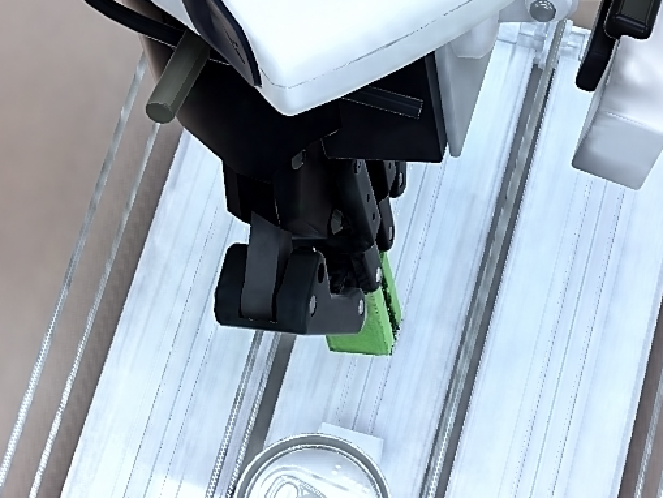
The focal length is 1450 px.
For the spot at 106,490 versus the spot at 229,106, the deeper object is the spot at 106,490.
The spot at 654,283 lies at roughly 60.4 centimetres from the camera.
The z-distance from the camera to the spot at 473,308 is 61.1 centimetres.
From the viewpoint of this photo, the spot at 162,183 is 63.1 centimetres away.
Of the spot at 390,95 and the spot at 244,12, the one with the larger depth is the spot at 390,95.
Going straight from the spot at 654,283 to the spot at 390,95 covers 28.7 centimetres.
